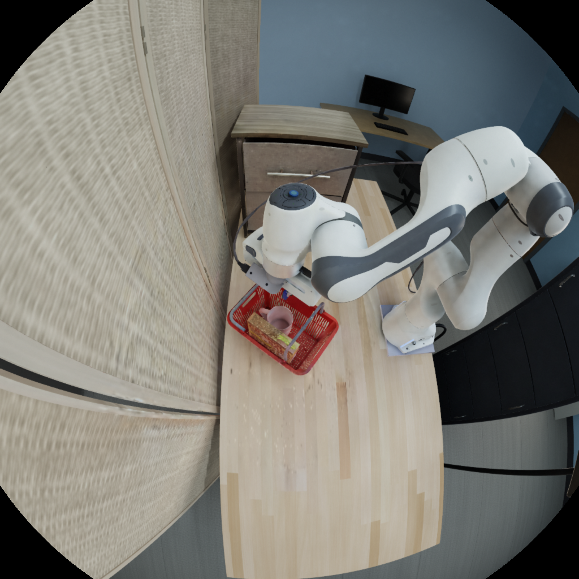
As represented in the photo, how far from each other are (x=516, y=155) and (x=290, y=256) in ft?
1.338

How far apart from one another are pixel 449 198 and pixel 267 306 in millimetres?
679

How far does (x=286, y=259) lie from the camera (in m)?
0.421

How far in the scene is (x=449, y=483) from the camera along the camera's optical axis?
3.505 ft

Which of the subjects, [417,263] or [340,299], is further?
[417,263]

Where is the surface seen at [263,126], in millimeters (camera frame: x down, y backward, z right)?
(-494, -612, -78)

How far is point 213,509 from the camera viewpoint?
0.985 m

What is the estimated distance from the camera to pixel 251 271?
524 millimetres

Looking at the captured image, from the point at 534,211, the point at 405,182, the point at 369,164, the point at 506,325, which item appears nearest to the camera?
the point at 534,211

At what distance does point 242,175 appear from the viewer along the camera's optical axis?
0.716 meters

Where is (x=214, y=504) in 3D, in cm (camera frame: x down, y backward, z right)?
(131.2, -100.7, -46.2)

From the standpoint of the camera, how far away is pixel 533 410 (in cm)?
41.7

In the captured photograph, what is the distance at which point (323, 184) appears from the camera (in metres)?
0.753

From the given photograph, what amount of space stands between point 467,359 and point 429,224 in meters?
0.888

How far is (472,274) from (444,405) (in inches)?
33.37

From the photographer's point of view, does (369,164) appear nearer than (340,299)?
No

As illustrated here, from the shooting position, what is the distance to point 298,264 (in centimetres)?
44.8

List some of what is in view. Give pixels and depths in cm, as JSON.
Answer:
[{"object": "red shopping basket", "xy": [305, 311], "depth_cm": 73.3}]
